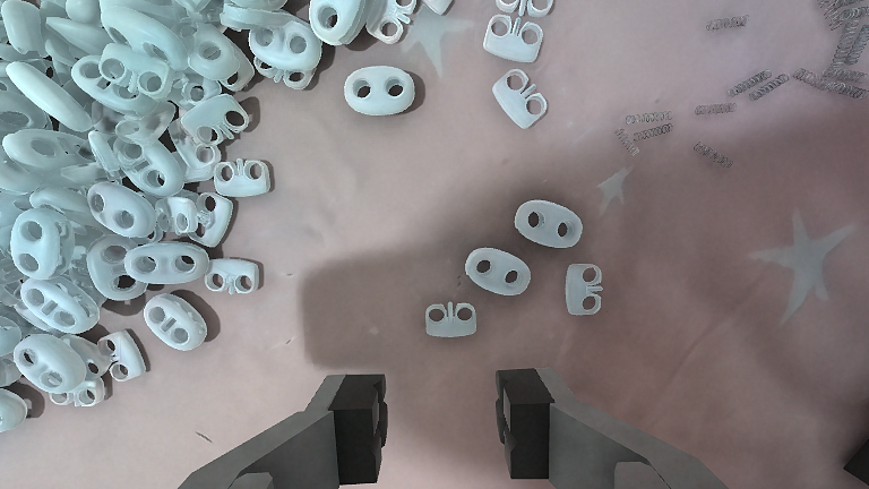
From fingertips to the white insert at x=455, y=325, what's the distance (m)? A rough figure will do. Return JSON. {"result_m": 0.03}
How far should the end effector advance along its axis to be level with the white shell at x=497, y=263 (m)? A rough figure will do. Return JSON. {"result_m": 0.02}
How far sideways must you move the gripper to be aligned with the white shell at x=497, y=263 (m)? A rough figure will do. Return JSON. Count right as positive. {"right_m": 0.02}
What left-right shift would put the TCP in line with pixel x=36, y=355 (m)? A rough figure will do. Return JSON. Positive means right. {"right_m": -0.13}
